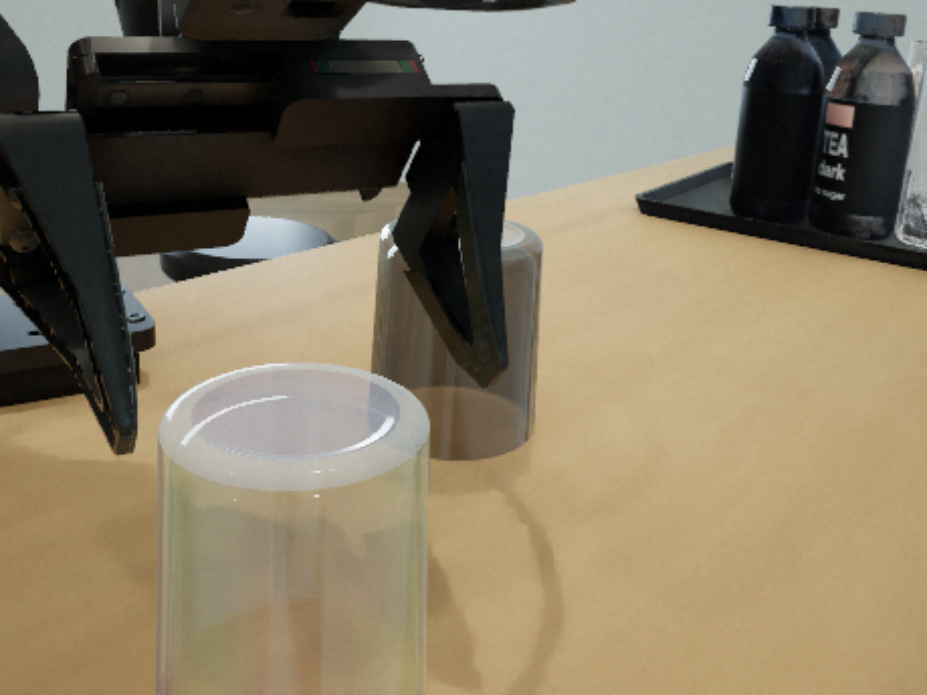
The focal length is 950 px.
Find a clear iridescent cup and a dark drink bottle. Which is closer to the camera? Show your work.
Clear iridescent cup: at (273, 552), depth ≈ 21.0 cm
Dark drink bottle: at (873, 114), depth ≈ 71.9 cm
Depths: 21.0 < 71.9
Closer to the camera: clear iridescent cup
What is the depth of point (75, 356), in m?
0.242
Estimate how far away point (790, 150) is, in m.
0.763
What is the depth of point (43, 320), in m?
0.252
